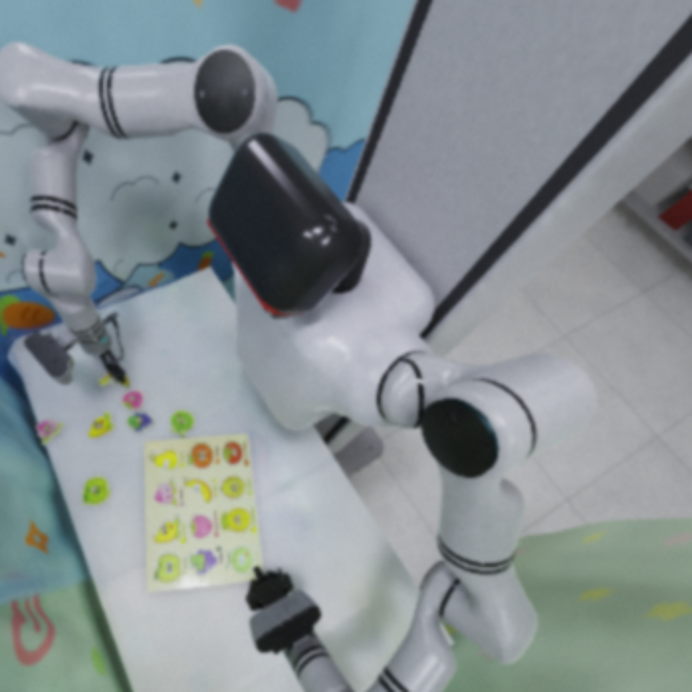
In terms of distance to the camera, between point x=379, y=393 and the fruit puzzle board seen at x=179, y=494 the larger belongs to the fruit puzzle board seen at x=179, y=494.
The vector from the fruit puzzle board seen at x=179, y=494 to point x=379, y=393 has a length of 498 millimeters.
Point x=318, y=106 has a depth from the camera of 926 millimeters.
Of point x=179, y=548 and point x=383, y=542, the lower depth value goes to point x=179, y=548.
Point x=106, y=629 appears at a camera distance of 516 millimeters.
Point x=304, y=421 sits 569 millimeters from the camera.
